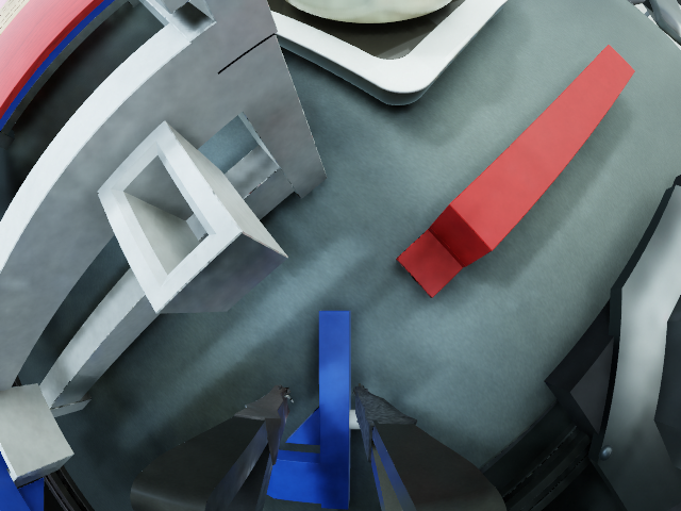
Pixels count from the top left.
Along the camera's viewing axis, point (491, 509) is 0.049 m out.
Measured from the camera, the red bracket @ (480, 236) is 0.122 m away.
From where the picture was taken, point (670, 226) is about 0.107 m away.
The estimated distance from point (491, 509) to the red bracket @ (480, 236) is 0.099 m.
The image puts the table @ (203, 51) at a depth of 0.058 m.
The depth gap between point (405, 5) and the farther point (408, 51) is 0.022 m.
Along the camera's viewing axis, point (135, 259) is 0.061 m out.
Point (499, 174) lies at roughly 0.125 m from the camera.
